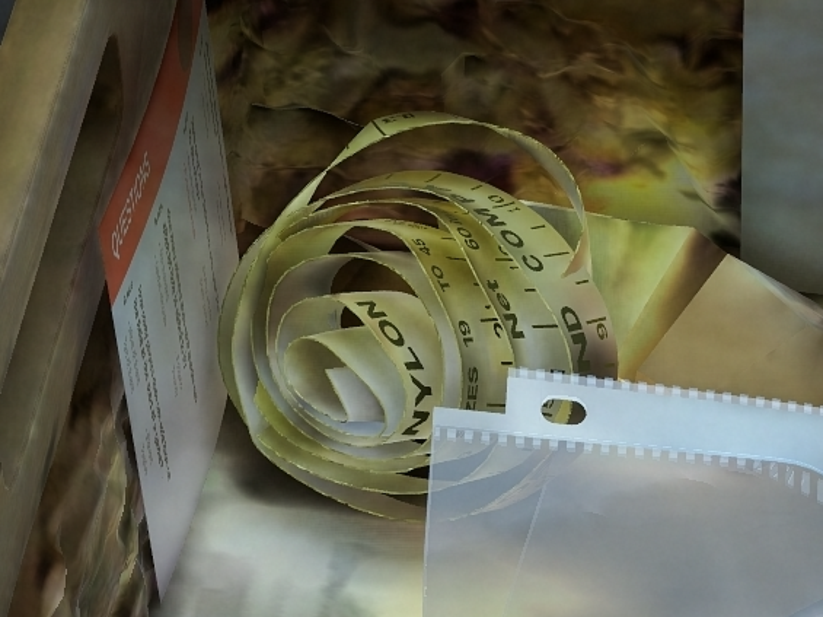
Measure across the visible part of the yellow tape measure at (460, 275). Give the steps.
True size ≈ 6.8 cm
Edges: (249, 431), (578, 189)
Size in pixels = √((578 − 249)² + (431 − 189)²) = 408 px
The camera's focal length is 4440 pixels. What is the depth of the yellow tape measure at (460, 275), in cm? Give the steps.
Depth = focal length × true size ÷ size in pixels = 4440 × 6.8 ÷ 408 = 74.0 cm
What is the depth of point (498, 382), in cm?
70.2
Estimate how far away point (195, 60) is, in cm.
68.7
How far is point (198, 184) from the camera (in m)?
0.696
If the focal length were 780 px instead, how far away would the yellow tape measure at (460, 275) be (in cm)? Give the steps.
Depth = focal length × true size ÷ size in pixels = 780 × 6.8 ÷ 408 = 13.0 cm
